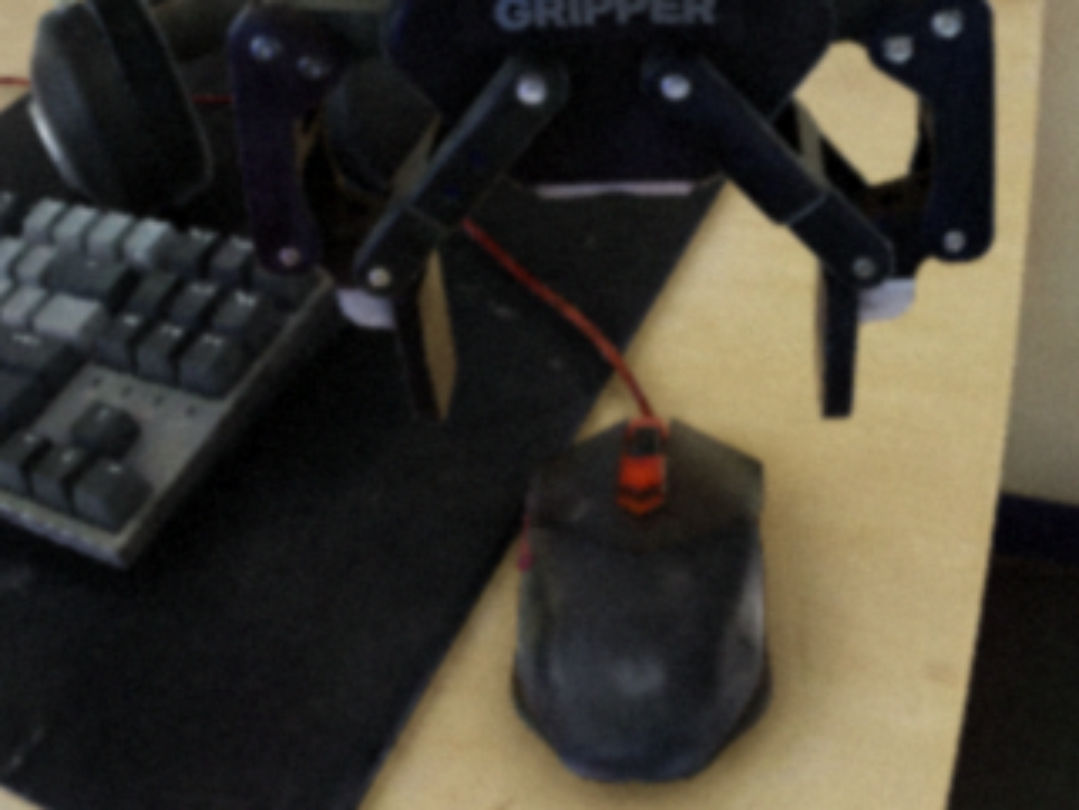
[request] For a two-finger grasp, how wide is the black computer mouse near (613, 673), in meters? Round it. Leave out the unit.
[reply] 0.06
